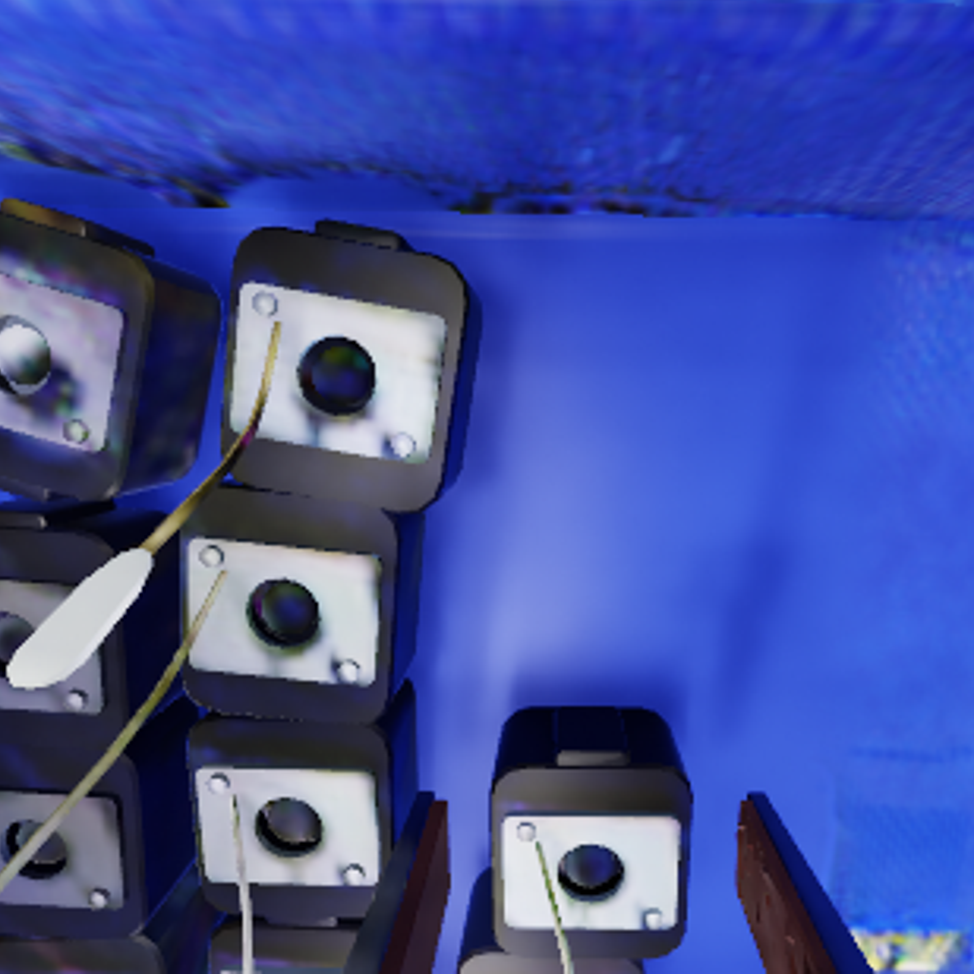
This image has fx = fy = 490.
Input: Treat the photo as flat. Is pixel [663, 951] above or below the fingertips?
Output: below
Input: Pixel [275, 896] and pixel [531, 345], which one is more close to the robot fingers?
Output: pixel [275, 896]
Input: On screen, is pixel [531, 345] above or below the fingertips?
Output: above
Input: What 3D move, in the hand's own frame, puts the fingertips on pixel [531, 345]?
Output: 13 mm left, 106 mm up, 30 mm forward
